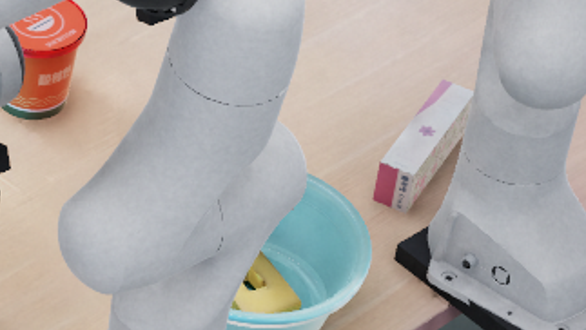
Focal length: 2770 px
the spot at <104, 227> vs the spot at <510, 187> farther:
spot at <510, 187>
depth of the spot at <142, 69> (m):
3.2
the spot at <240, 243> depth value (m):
2.5
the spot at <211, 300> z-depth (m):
2.6
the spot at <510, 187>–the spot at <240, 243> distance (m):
0.5
